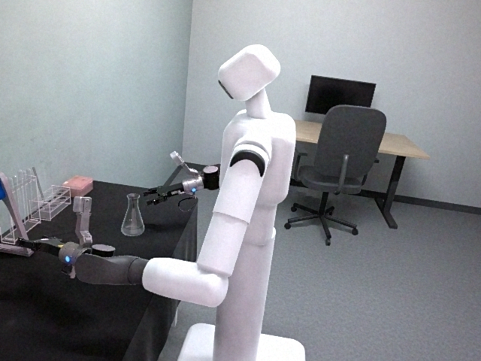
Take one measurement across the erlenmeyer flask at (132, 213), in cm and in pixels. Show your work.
Actual size ≈ 15.7 cm
Opposite edges: (132, 193), (132, 235)
Apparent size = 235 - 193 = 42 px
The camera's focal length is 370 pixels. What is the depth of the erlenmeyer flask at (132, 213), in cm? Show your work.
Depth = focal length · actual size / apparent size = 370 · 15.7 / 42 = 138.3 cm
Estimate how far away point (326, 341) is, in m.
2.010
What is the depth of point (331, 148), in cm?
271.9
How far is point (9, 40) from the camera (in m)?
1.194
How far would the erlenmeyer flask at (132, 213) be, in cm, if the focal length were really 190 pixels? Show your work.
Depth = focal length · actual size / apparent size = 190 · 15.7 / 42 = 71.0 cm
